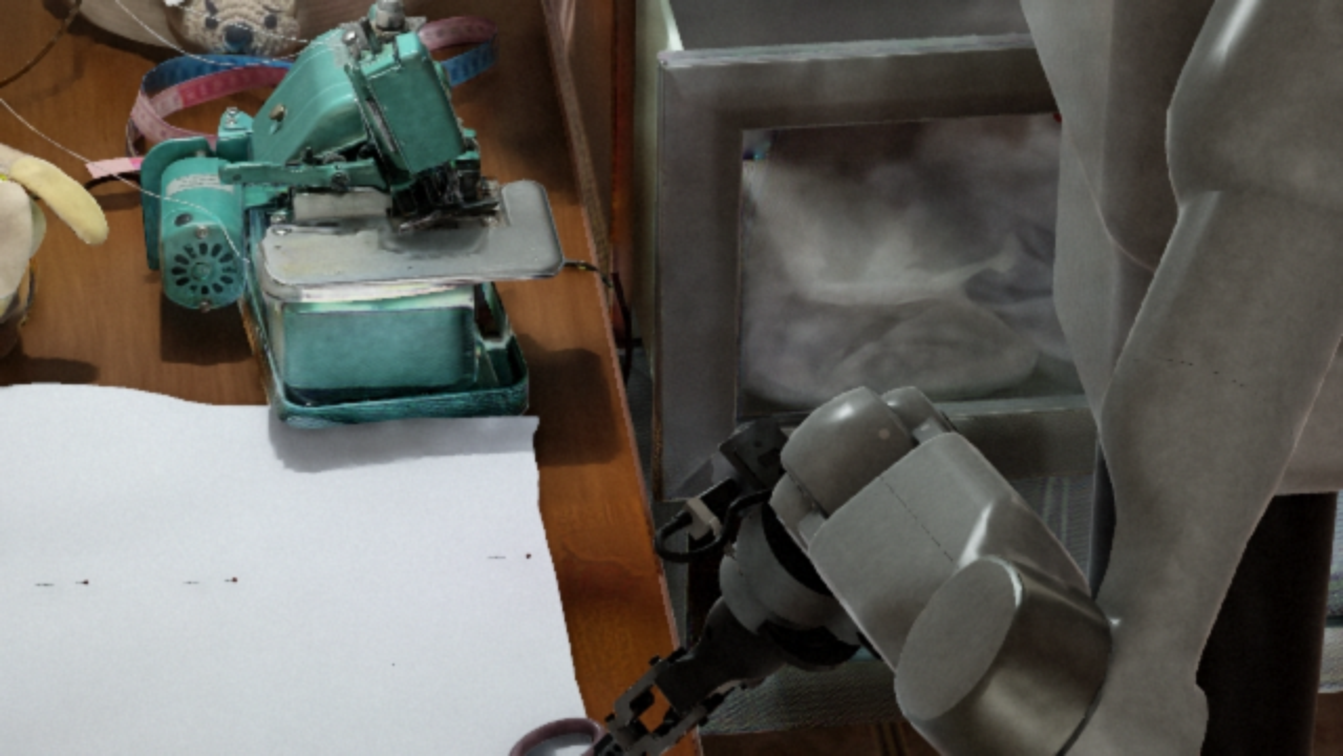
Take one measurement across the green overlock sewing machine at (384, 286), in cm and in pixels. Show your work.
Real span ~ 23.4 cm
Endpoints: (264, 104), (471, 417)
Span in the image = sqrt((471 - 264)**2 + (417 - 104)**2) = 375 px
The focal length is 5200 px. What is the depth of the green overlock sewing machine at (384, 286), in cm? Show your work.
Distance from the camera = focal length * real span / span in the image = 5200 * 23.4 / 375 = 324.5 cm
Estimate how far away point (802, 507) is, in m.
2.570
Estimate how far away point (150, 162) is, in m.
3.248
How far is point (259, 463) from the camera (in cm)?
310.0
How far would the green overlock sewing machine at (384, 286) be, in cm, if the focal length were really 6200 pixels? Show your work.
Distance from the camera = focal length * real span / span in the image = 6200 * 23.4 / 375 = 386.9 cm
